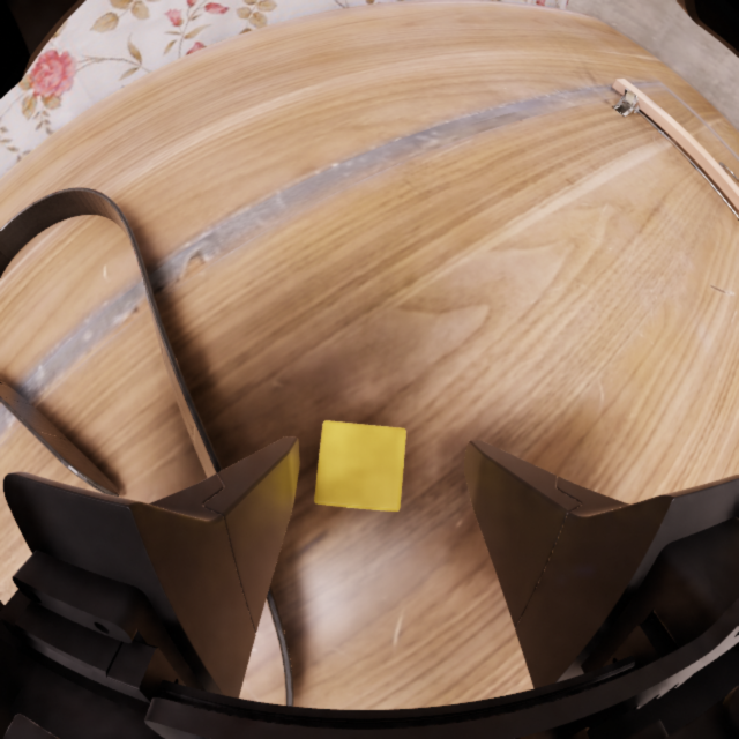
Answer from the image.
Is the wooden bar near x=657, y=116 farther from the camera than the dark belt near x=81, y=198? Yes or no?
Yes
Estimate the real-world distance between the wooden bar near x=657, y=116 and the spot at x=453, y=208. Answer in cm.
31.5
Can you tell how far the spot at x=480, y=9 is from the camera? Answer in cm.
29.0
